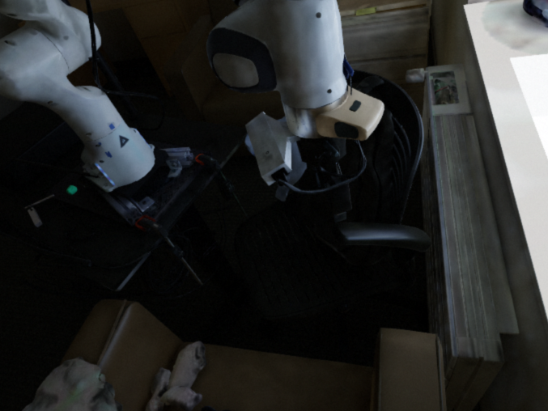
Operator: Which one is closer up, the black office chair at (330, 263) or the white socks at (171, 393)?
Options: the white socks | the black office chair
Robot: the white socks
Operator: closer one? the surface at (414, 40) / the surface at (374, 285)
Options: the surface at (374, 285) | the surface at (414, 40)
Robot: the surface at (374, 285)
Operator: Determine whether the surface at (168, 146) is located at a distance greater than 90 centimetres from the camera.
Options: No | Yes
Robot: Yes
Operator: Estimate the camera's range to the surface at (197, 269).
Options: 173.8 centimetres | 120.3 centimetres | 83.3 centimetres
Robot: 173.8 centimetres
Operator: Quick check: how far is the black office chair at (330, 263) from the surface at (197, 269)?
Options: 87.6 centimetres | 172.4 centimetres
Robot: 87.6 centimetres
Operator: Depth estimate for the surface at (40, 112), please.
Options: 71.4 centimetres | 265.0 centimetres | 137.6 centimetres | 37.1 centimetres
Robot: 137.6 centimetres
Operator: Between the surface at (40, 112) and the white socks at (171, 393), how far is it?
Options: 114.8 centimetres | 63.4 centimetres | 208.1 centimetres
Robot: 114.8 centimetres
